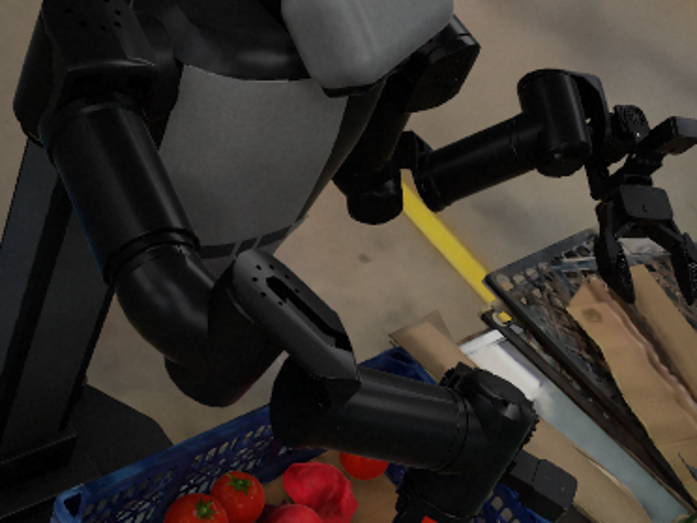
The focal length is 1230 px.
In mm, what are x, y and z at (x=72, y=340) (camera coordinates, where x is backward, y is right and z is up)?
(-1747, -395, -112)

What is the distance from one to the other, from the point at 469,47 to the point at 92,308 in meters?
0.679

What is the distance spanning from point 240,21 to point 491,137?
525mm

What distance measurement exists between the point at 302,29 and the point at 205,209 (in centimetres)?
24.4

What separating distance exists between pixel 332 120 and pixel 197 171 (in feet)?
0.493

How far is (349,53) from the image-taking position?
1.075 metres

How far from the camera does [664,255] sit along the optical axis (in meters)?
2.125

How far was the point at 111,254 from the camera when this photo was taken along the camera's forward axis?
38.48 inches

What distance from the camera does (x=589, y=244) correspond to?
208.8 centimetres

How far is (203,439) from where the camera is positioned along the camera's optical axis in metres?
1.293

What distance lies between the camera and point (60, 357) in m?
1.762

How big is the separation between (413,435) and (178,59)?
406 millimetres

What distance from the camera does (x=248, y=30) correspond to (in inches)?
45.48

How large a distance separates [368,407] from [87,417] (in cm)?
121.7

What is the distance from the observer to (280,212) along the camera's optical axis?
132.8 centimetres

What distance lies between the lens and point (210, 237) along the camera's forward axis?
1292 mm

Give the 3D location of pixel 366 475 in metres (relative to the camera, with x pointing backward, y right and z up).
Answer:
(-1.495, 0.022, -0.262)

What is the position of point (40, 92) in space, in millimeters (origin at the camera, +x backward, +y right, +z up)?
(-1081, -271, 148)
